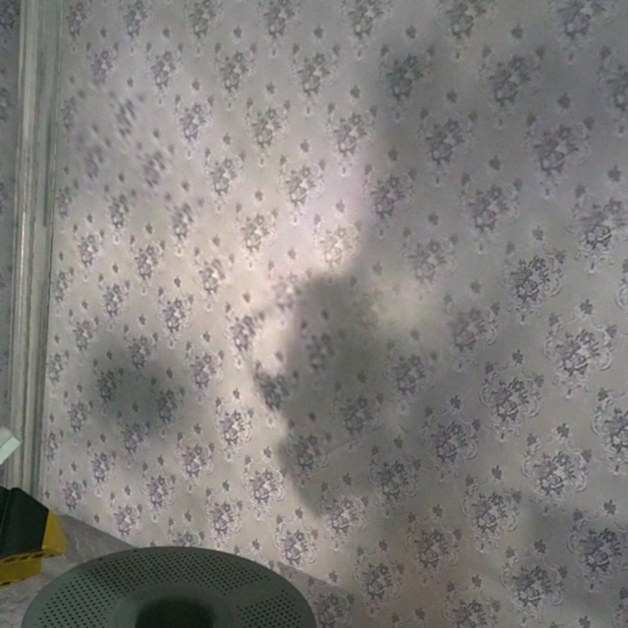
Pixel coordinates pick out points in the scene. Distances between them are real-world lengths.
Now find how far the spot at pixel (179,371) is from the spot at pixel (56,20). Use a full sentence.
The Euclidean distance from the spot at pixel (56,20) to the spot at pixel (179,371) measures 54.0 cm.

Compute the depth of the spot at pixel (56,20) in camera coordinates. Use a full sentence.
The camera sees the spot at pixel (56,20) at a depth of 101.3 cm.

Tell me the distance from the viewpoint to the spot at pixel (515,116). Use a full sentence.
The depth of the spot at pixel (515,116) is 71.0 cm.

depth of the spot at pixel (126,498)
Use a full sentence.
Looking through the camera, the spot at pixel (126,498) is about 103.7 cm away.

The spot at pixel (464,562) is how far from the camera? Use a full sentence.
The z-distance from the camera to the spot at pixel (464,562) is 78.3 cm.

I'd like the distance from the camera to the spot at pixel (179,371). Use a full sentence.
The scene depth at the spot at pixel (179,371) is 96.4 cm.

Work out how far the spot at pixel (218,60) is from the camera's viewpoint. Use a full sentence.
Looking through the camera, the spot at pixel (218,60) is about 88.3 cm away.

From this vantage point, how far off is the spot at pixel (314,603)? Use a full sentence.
The spot at pixel (314,603) sits 88.7 cm from the camera.

